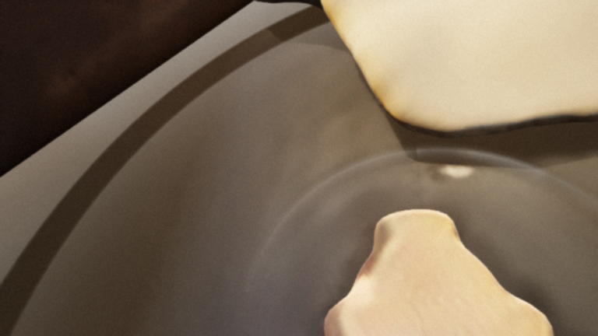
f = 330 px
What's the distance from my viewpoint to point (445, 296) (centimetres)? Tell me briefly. 6.3 cm or so.
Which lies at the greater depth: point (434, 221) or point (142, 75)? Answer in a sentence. Point (142, 75) is further.
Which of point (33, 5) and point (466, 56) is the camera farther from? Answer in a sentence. Point (33, 5) is deeper.
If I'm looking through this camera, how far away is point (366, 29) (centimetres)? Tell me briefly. Maybe 10.4 cm.
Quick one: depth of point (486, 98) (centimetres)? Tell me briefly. Around 8.7 cm.
